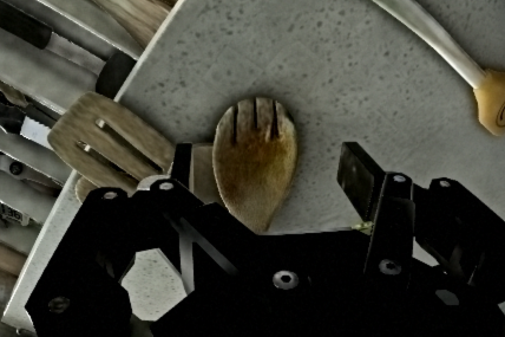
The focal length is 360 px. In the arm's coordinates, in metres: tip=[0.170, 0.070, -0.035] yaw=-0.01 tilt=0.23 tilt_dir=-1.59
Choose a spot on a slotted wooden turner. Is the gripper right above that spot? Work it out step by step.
Slotted wooden turner: at (61, 138)
Where the gripper would land: (249, 92)
Offset right in the image: about -0.119 m
Offset up in the image: about -0.018 m
Image right, in the arm's axes = (cos(yaw), sin(yaw)) = (cos(-0.01), sin(-0.01)) = (1.000, -0.010)
Image up, in the arm's axes = (-sin(yaw), cos(yaw)) = (0.010, 1.000)
Move = offset right * image right + offset up * image up = -0.119 * (1.000, -0.010) + (-0.018) * (0.010, 1.000) = (-0.119, -0.017) m
Goal = tip + move = (0.170, 0.070) + (-0.119, -0.017) = (0.051, 0.053) m
Distance to move = sqrt((-0.119)^2 + (-0.017)^2) = 0.120 m
Lined up (within 0.02 m)? 0.120 >= 0.02, so no
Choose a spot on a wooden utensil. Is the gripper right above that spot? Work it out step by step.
Wooden utensil: at (256, 195)
Where the gripper would land: (249, 92)
Offset right in the image: about 0.008 m
Offset up in the image: about -0.073 m
Image right, in the arm's axes = (cos(yaw), sin(yaw)) = (cos(-0.01), sin(-0.01)) = (1.000, -0.010)
Image up, in the arm's axes = (-sin(yaw), cos(yaw)) = (0.010, 1.000)
Move = offset right * image right + offset up * image up = 0.008 * (1.000, -0.010) + (-0.073) * (0.010, 1.000) = (0.007, -0.073) m
Goal = tip + move = (0.170, 0.070) + (0.007, -0.073) = (0.177, -0.003) m
Distance to move = sqrt(0.007^2 + (-0.073)^2) = 0.073 m
Lined up (within 0.02 m)? 0.073 >= 0.02, so no
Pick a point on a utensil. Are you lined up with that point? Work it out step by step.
Utensil: at (496, 94)
Where the gripper would land: (249, 92)
Offset right in the image: about 0.190 m
Offset up in the image: about 0.012 m
Image right, in the arm's axes = (cos(yaw), sin(yaw)) = (cos(-0.01), sin(-0.01)) = (1.000, -0.010)
Image up, in the arm's axes = (-sin(yaw), cos(yaw)) = (0.010, 1.000)
Move = offset right * image right + offset up * image up = 0.190 * (1.000, -0.010) + 0.012 * (0.010, 1.000) = (0.190, 0.010) m
Goal = tip + move = (0.170, 0.070) + (0.190, 0.010) = (0.360, 0.080) m
Distance to move = sqrt(0.190^2 + 0.010^2) = 0.190 m
Lined up (within 0.02 m)? 0.190 >= 0.02, so no
